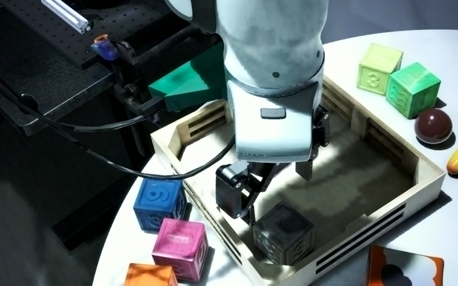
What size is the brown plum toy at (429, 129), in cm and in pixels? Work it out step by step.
Actual span ≈ 5.2 cm
Edges: (420, 139), (446, 113)
Span in the image = √((446 - 420)² + (139 - 113)²) = 37 px
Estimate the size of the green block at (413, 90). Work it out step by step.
Actual span ≈ 8.3 cm
Edges: (394, 72), (432, 107)
Span in the image = √((432 - 394)² + (107 - 72)²) = 52 px
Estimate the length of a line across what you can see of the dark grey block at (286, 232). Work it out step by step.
Actual span ≈ 7.3 cm
Edges: (265, 256), (302, 214)
Span in the image = √((302 - 265)² + (256 - 214)²) = 56 px
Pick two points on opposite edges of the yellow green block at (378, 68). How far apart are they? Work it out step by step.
Actual span ≈ 7.5 cm
Edges: (371, 92), (385, 46)
Span in the image = √((385 - 371)² + (92 - 46)²) = 48 px
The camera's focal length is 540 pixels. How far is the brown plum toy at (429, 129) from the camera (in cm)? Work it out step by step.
Depth = focal length × actual span / span in the image = 540 × 5.2 / 37 = 75.9 cm
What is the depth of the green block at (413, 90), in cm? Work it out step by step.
Depth = focal length × actual span / span in the image = 540 × 8.3 / 52 = 86.2 cm
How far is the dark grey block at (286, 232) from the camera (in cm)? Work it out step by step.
Depth = focal length × actual span / span in the image = 540 × 7.3 / 56 = 70.4 cm
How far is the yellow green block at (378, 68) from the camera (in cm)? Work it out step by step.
Depth = focal length × actual span / span in the image = 540 × 7.5 / 48 = 84.4 cm
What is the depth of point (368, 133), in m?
0.80
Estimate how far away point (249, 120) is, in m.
0.44
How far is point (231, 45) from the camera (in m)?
0.44
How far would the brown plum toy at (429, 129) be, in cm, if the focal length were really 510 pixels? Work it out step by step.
Depth = focal length × actual span / span in the image = 510 × 5.2 / 37 = 71.7 cm
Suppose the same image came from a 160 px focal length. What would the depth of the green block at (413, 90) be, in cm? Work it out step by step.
Depth = focal length × actual span / span in the image = 160 × 8.3 / 52 = 25.5 cm
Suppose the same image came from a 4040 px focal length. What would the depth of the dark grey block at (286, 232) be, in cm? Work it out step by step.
Depth = focal length × actual span / span in the image = 4040 × 7.3 / 56 = 526.6 cm
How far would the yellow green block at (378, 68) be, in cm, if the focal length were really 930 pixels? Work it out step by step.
Depth = focal length × actual span / span in the image = 930 × 7.5 / 48 = 145.3 cm
